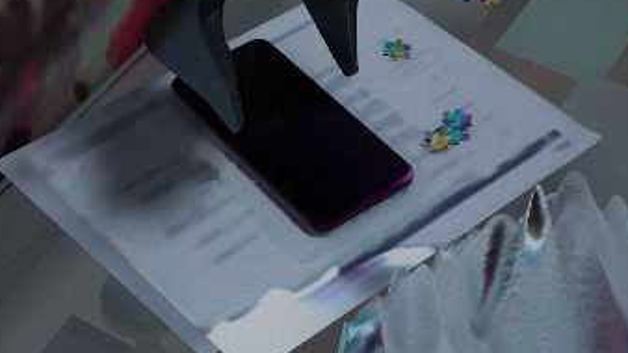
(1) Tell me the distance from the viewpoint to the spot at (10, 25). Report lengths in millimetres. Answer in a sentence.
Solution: The spot at (10, 25) is at a depth of 1128 mm.
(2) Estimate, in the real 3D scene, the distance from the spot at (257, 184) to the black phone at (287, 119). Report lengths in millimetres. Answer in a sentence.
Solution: The segment joining the spot at (257, 184) and the black phone at (287, 119) has a length of 54 mm.
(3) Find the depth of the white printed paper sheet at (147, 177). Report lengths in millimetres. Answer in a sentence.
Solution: The white printed paper sheet at (147, 177) appears at a camera distance of 942 mm.
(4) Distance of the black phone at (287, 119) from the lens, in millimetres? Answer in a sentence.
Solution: The estimated depth of the black phone at (287, 119) from the camera is 967 mm.
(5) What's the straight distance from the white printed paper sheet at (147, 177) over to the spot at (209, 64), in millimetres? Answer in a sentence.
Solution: The distance separating the white printed paper sheet at (147, 177) and the spot at (209, 64) is roughly 94 mm.
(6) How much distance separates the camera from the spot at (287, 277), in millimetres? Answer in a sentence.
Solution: From the viewpoint of this photo, the spot at (287, 277) is 885 mm away.
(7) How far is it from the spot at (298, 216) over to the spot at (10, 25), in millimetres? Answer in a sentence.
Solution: From the spot at (298, 216) to the spot at (10, 25) it is 340 mm.
